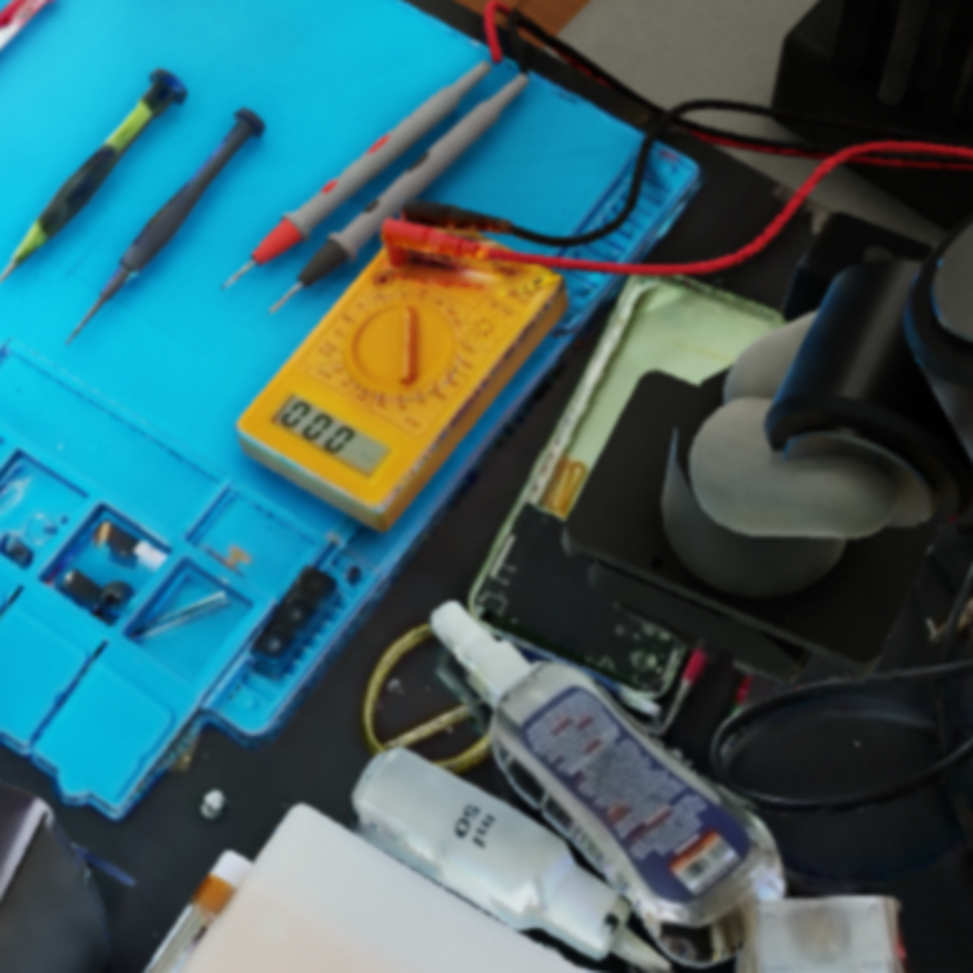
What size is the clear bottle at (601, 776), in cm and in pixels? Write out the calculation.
True span ≈ 11.2 cm
Endpoints: (514, 688), (745, 920)
Span in the image = √((745 − 514)² + (920 − 688)²) = 327 px
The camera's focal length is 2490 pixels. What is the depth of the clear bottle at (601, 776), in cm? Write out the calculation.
Distance = focal length × true span ÷ span in the image = 2490 × 11.2 ÷ 327 = 85.3 cm
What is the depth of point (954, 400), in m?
0.595
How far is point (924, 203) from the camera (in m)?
1.560
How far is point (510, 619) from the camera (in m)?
0.894
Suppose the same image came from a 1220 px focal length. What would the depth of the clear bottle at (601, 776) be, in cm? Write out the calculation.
Distance = focal length × true span ÷ span in the image = 1220 × 11.2 ÷ 327 = 41.8 cm
